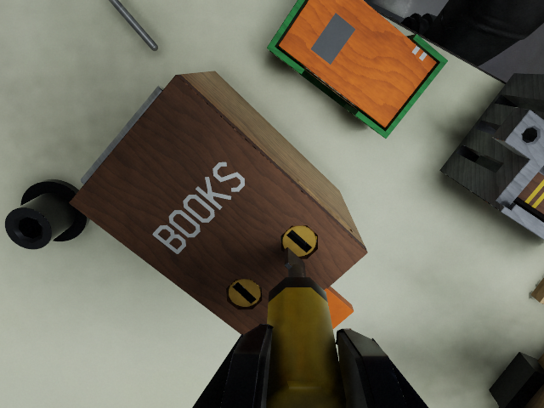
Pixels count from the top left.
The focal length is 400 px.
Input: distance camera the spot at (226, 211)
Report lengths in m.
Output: 0.178 m
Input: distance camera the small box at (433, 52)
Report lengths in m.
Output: 0.200 m
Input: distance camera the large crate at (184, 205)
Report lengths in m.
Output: 0.177 m
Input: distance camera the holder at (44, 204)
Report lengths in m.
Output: 0.256 m
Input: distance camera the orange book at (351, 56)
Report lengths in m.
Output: 0.204 m
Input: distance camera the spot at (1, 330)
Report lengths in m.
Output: 0.319 m
